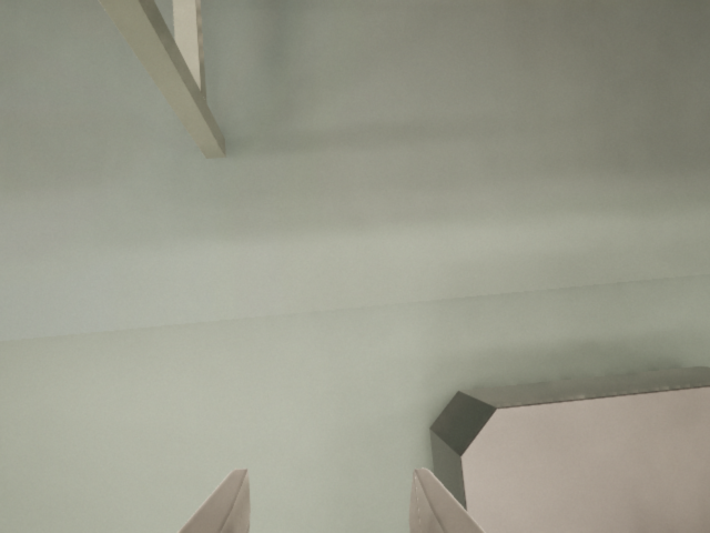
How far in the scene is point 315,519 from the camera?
3.000ft

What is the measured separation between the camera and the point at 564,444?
28.45 inches

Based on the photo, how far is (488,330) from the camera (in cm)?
98.0

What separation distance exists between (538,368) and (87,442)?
2.828 feet

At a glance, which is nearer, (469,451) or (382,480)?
(469,451)

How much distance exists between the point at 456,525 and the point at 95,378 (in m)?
0.992

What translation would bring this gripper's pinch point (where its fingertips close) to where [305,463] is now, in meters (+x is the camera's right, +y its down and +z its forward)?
(-0.087, 0.320, 0.821)

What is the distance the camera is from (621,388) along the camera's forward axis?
31.36 inches

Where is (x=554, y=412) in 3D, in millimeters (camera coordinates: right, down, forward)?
(292, 214, 728)

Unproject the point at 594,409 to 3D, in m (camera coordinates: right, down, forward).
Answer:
(0.353, 0.210, 0.732)

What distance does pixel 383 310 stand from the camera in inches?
38.24

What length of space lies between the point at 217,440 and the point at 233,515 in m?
0.912

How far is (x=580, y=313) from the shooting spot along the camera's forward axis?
0.996m

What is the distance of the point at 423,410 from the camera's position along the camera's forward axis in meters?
0.952

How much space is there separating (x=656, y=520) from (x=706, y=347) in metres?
0.446

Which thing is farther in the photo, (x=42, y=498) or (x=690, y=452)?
(x=42, y=498)

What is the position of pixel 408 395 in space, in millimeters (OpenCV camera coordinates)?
(103, 248, 954)

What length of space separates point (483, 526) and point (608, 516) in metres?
0.184

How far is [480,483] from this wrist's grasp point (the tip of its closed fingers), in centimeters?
68.3

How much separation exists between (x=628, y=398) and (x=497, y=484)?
235 millimetres

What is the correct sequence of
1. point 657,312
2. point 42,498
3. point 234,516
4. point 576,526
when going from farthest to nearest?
point 657,312 → point 42,498 → point 576,526 → point 234,516

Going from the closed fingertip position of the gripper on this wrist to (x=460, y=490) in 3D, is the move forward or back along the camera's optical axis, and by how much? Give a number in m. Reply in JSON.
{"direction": "forward", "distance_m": 0.618}

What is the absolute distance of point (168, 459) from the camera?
911 millimetres

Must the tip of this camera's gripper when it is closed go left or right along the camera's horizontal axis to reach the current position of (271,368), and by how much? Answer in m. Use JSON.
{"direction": "left", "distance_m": 0.154}

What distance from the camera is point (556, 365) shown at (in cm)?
97.9

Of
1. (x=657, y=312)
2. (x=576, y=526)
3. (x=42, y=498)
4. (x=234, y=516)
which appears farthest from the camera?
(x=657, y=312)

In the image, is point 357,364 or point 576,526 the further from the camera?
point 357,364
